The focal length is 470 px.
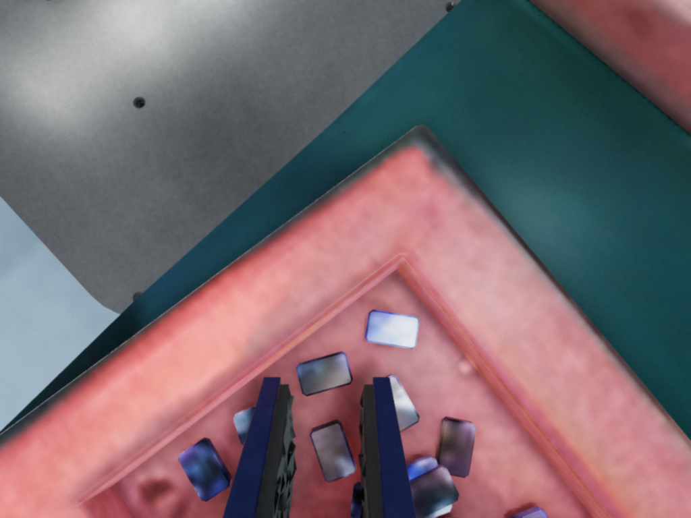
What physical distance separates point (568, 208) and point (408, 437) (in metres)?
0.087

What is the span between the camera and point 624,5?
136 mm

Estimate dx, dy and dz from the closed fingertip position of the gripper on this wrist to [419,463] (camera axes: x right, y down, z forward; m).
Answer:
(0.022, 0.012, 0.006)

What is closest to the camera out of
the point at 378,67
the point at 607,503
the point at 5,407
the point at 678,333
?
the point at 607,503

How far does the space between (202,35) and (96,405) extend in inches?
19.39

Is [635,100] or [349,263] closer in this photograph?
[349,263]

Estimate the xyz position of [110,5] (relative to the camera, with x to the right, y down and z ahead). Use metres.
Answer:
(-0.256, -0.276, 0.512)

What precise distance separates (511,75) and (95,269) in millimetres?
450

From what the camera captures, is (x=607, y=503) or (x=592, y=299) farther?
(x=592, y=299)

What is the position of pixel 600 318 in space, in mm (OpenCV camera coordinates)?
(78, 18, 144)

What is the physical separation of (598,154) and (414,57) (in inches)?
2.65

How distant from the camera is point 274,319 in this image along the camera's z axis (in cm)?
11.2

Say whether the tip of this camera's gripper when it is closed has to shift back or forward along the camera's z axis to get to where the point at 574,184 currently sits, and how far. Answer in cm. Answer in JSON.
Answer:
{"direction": "forward", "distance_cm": 4.0}

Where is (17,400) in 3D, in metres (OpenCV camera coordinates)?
(-0.572, 0.247, 0.823)

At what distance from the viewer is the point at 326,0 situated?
0.513 meters

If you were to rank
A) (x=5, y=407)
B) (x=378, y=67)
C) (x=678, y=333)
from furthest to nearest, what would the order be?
(x=5, y=407)
(x=378, y=67)
(x=678, y=333)

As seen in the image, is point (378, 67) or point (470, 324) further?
point (378, 67)

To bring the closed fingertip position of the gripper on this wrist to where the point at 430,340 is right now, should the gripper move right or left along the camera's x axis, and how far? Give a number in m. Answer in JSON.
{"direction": "right", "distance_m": 0.027}

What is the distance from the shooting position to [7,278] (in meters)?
0.849

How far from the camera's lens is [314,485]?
121 mm

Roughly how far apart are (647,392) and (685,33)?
99 millimetres

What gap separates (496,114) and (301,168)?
0.215ft

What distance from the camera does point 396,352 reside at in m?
0.125

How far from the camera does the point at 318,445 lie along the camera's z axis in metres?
0.119

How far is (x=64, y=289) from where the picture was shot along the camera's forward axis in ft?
2.778

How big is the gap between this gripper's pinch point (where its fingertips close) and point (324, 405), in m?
0.014

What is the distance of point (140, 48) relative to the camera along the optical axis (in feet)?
1.658
